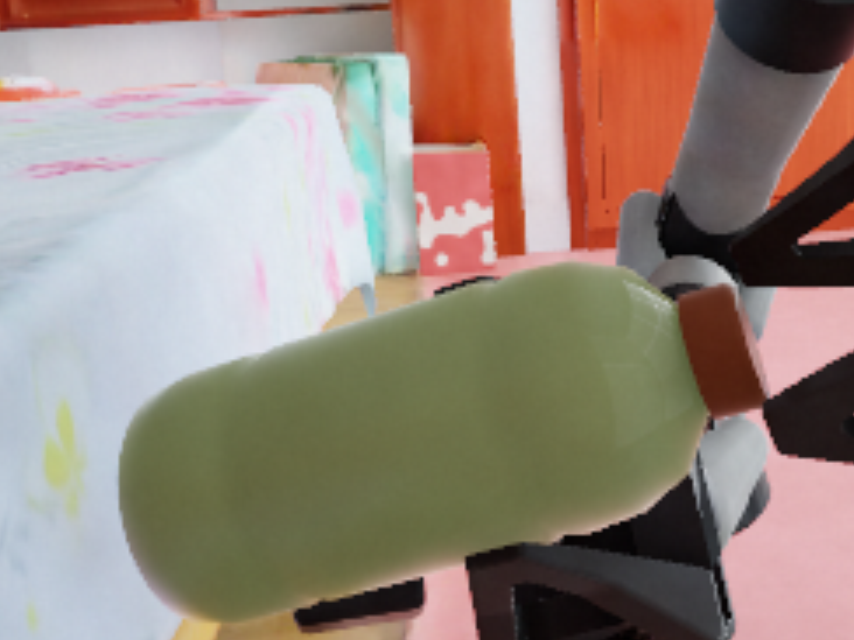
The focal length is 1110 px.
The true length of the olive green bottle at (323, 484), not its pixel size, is 13.5 cm.
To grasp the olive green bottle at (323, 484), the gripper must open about 6.0 cm.
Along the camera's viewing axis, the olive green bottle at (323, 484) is 24.2 cm out.
